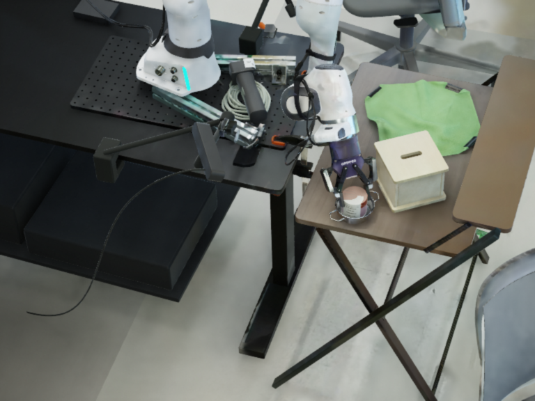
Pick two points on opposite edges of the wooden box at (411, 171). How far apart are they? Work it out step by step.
Physical size ≈ 18.6 cm
Edges: (402, 135), (420, 206)
Size in the image = √((420 - 402)² + (206 - 135)²) = 73 px
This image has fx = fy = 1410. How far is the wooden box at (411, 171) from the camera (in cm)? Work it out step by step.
Distance from the camera = focal length · physical size / size in the image = 1410 · 18.6 / 73 = 359.3 cm
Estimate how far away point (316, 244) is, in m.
4.441
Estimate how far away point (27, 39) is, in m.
3.965
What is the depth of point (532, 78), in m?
3.739
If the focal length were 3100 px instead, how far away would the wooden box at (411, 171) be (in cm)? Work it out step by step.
Distance from the camera = focal length · physical size / size in the image = 3100 · 18.6 / 73 = 789.9 cm
